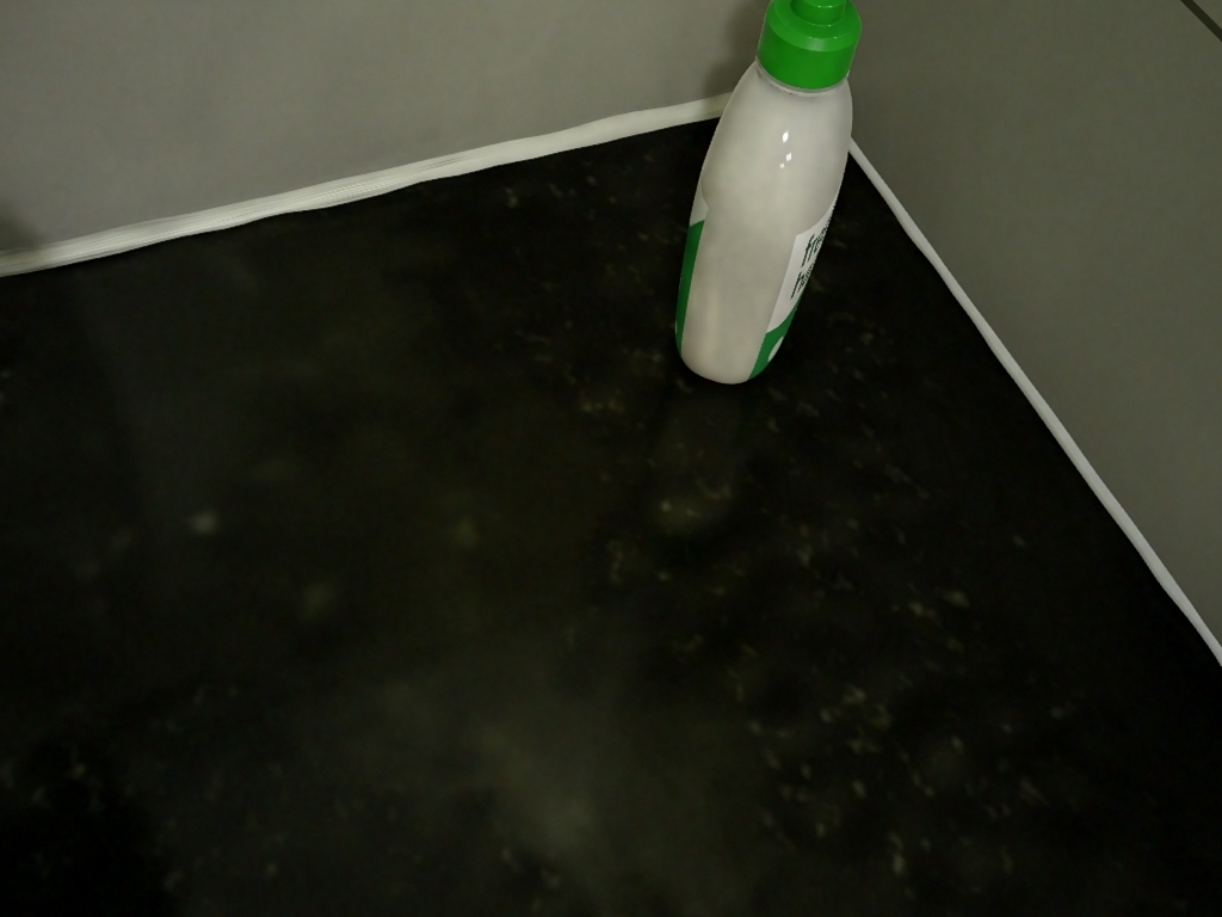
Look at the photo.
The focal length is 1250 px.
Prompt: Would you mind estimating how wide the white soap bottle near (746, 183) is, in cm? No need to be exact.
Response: 5

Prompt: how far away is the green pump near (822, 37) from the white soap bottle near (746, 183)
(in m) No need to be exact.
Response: 0.05

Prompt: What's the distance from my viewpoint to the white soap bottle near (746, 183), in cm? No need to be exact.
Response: 39

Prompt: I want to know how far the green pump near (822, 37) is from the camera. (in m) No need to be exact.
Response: 0.36

